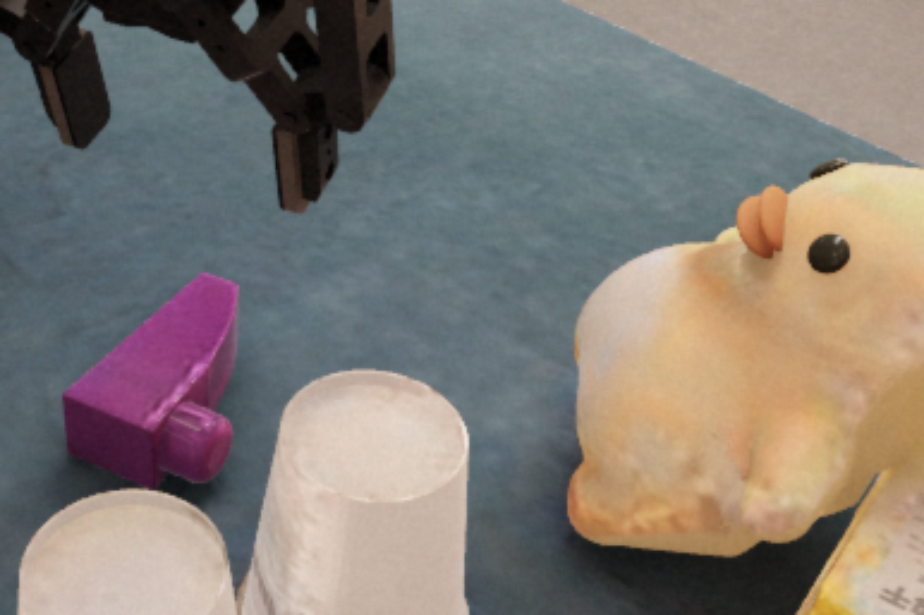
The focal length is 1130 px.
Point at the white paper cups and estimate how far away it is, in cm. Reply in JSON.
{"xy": [379, 489], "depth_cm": 30.6}
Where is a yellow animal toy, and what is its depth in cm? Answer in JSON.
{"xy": [750, 372], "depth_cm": 37.6}
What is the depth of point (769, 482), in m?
0.355
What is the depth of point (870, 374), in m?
0.364
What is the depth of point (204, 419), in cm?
42.3
